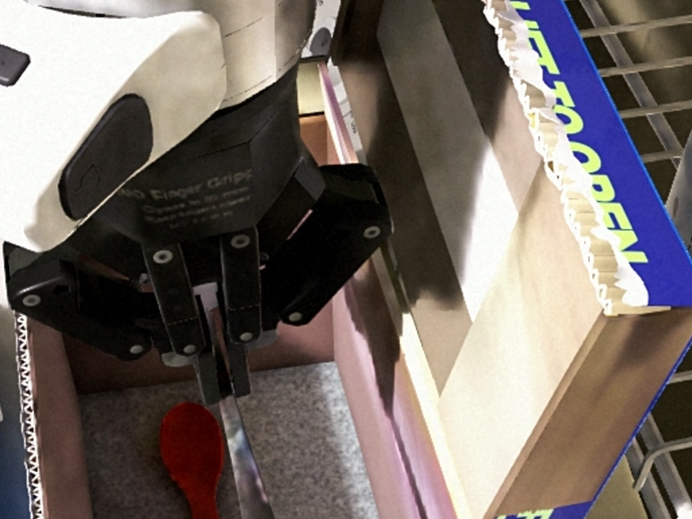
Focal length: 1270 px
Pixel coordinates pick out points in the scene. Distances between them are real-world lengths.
dist the spot at (195, 382) to the spot at (46, 417)? -> 21.3 centimeters
camera-to-spot at (490, 356) minus camera-to-spot at (571, 239)? -> 5.6 centimeters
What's the depth of the spot at (124, 142) in this frame? -> 30.1 centimeters
Estimate the camera's range to the spot at (174, 65). -> 29.8 centimeters
The spot at (238, 101) — depth? -> 32.5 centimeters
What's the z-distance of the spot at (195, 382) from the camera? -> 74.4 centimeters
How far away does the spot at (46, 417) sit from the point where this was shot? -> 53.4 centimeters
